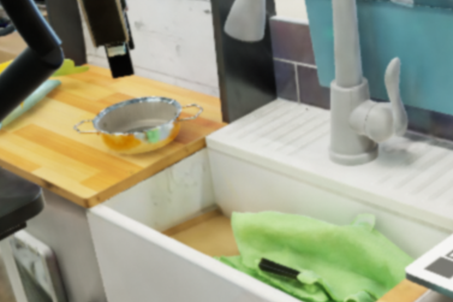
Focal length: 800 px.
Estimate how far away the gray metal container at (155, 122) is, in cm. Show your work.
True size: about 11.6 cm
Edges: (97, 133), (201, 112)
Size in pixels = sqrt((201 - 97)^2 + (133 - 112)^2) = 106 px
Distance from the camera = focal length * true size / size in pixels = 800 * 11.6 / 106 = 87.5 cm
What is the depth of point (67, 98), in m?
1.044
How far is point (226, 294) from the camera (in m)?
0.676
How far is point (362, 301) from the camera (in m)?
0.690
